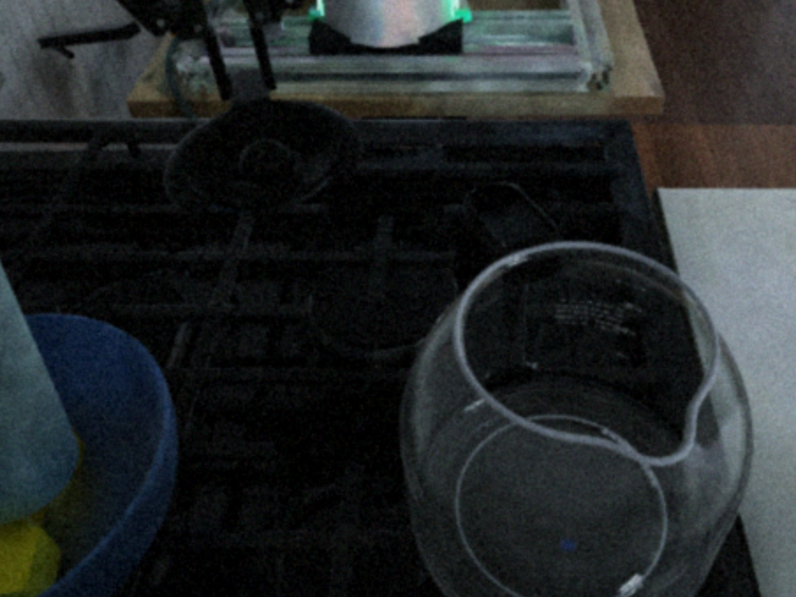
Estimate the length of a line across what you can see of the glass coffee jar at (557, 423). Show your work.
Real size ≈ 13.7 cm
Edges: (406, 375), (748, 484)
Apparent size = √((748 − 406)² + (484 − 375)²) = 359 px
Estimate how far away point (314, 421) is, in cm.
48.8
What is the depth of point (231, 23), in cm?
88.1
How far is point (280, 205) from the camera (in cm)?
37.4
